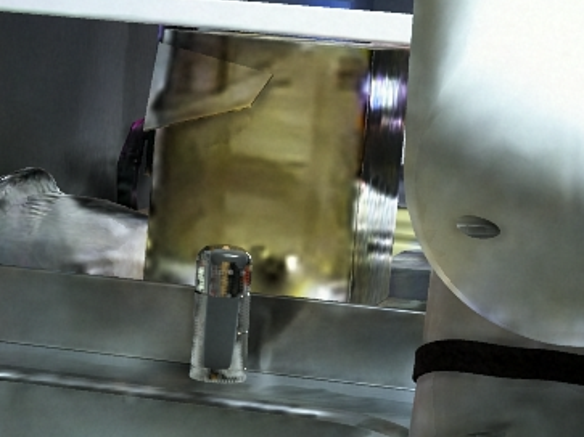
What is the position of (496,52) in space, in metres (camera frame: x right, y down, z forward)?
(0.058, -0.047, 0.588)

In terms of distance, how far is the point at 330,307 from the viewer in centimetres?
164.2

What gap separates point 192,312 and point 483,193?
1105 millimetres

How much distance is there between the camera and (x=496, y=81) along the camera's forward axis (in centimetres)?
58.2

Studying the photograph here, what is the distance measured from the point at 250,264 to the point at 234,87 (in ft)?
0.72

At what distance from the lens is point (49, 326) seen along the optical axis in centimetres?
170.4

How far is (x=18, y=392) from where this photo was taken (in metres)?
1.57

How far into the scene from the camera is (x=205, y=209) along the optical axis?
5.881ft

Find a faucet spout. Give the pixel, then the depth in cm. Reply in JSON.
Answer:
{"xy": [221, 283], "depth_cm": 134.4}

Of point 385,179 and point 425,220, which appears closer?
point 425,220

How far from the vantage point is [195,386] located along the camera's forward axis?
1582 millimetres

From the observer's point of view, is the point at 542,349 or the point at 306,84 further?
the point at 306,84

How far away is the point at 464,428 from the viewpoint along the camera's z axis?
27.61 inches

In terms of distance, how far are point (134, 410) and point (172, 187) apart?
300 millimetres

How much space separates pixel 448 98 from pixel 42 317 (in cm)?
114.7

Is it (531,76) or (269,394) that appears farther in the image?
(269,394)

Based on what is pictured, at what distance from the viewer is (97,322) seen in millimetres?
1693

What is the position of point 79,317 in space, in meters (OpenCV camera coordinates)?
(-0.174, 0.081, 1.696)
